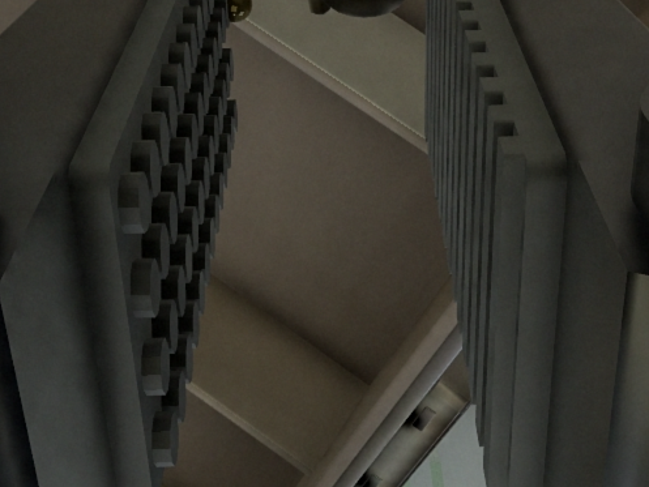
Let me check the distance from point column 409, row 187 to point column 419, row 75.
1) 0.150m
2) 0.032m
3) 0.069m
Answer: 2) 0.032m
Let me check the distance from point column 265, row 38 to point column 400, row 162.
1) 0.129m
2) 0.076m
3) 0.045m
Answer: 3) 0.045m
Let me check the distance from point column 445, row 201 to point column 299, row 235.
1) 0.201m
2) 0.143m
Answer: 2) 0.143m
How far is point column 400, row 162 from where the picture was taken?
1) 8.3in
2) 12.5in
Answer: 1) 8.3in
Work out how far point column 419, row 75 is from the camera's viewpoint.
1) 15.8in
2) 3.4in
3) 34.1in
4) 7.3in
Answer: 4) 7.3in
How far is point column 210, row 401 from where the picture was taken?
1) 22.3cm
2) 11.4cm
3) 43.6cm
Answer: 1) 22.3cm
